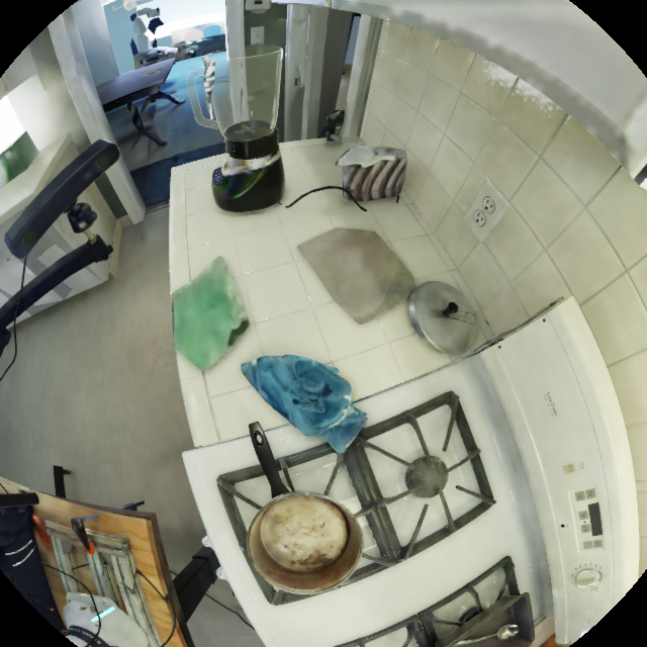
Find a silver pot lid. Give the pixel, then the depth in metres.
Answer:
(432,324), 0.514 metres

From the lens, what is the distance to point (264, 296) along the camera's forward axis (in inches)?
20.64

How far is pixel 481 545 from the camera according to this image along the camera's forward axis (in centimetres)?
36.4

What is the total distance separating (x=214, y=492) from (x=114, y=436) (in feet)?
4.155

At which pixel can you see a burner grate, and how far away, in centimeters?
[457,417], 47.2 centimeters

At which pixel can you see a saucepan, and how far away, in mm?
(311, 523), 351 mm

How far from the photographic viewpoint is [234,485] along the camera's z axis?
38.3 centimetres

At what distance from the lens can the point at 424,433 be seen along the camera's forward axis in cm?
48.5

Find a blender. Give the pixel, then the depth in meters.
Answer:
(236,190), 0.543 meters

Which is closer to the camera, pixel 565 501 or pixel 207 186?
pixel 565 501

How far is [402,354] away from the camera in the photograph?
0.501m

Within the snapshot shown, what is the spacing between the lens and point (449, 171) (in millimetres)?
508

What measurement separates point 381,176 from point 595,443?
67.2cm

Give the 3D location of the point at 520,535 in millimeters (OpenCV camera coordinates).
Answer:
(419, 452, 368)

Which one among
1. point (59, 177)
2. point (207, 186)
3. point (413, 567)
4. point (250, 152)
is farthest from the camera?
point (207, 186)

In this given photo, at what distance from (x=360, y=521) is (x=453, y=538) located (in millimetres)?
186

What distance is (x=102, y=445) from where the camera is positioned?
110.4 centimetres

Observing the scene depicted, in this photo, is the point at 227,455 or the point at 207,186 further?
the point at 207,186

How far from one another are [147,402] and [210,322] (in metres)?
1.136

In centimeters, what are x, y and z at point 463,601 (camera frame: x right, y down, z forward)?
(29.5, 58.5, 32.5)

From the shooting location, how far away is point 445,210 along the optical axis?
57.1 cm
